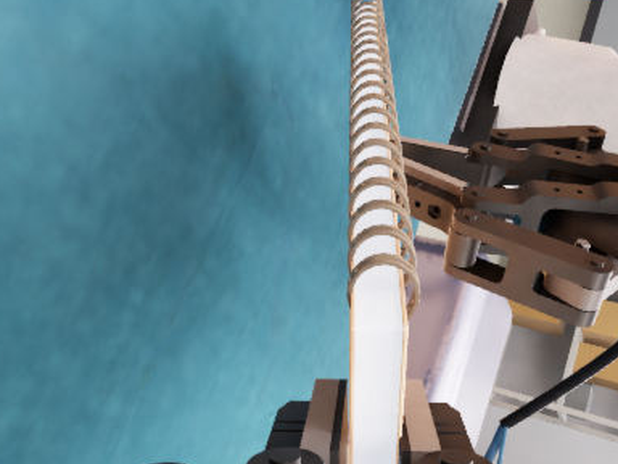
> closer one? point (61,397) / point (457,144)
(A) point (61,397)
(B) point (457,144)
A
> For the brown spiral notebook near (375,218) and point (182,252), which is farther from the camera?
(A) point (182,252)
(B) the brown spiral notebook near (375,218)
A
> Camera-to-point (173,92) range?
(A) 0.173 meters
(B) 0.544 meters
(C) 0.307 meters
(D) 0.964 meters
C
